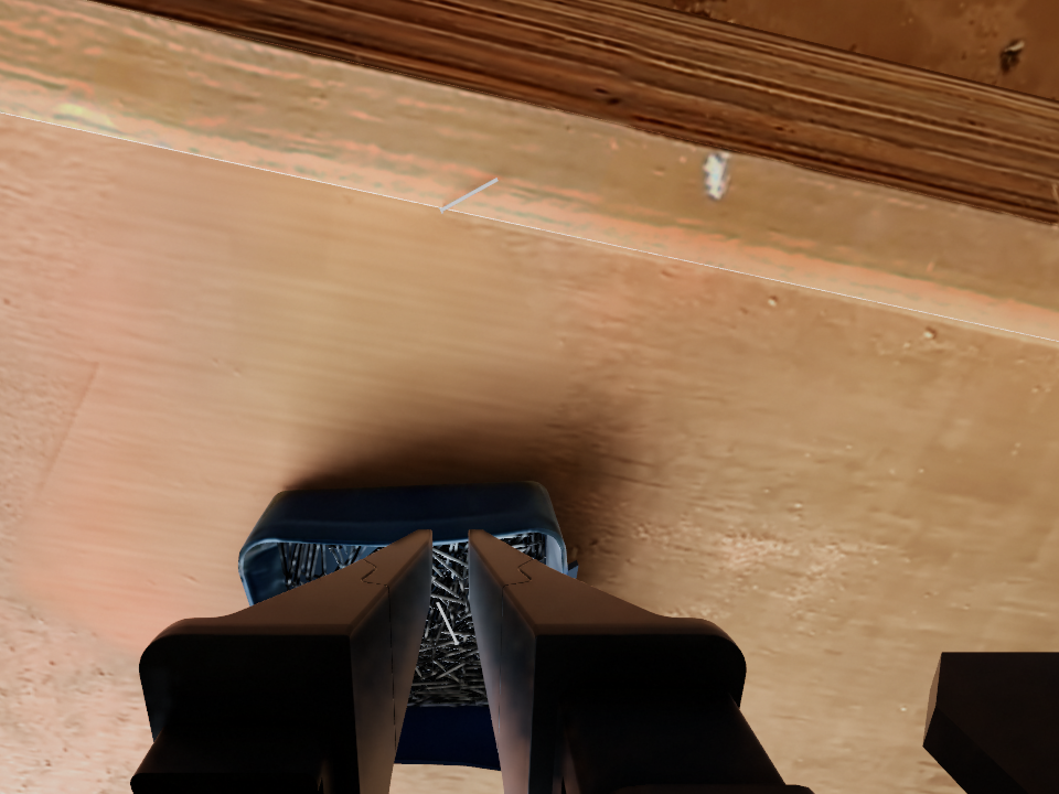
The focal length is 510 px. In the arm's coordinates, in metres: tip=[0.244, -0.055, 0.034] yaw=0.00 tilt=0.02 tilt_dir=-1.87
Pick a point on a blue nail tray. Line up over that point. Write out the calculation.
Blue nail tray: at (351, 511)
Where the gripper would land: (452, 464)
Error right in the image ≈ -0.034 m
Error up in the image ≈ -0.009 m
Image right, in the arm's axes = (cos(yaw), sin(yaw)) = (cos(0.00), sin(0.00)) = (1.000, 0.000)
Image up, in the arm's axes = (-sin(yaw), cos(yaw)) = (0.000, 1.000)
Move = error right × image right + error up × image up = -0.034 × (1.000, 0.000) + (-0.009) × (0.000, 1.000) = (-0.034, -0.009) m
New position = tip + move = (0.244, -0.055) + (-0.034, -0.009) = (0.210, -0.064) m
Distance to move = √((-0.034)² + (-0.009)²) = 0.035 m
Lined up before the move (within 0.02 m)? 0.035 ≥ 0.02, so no
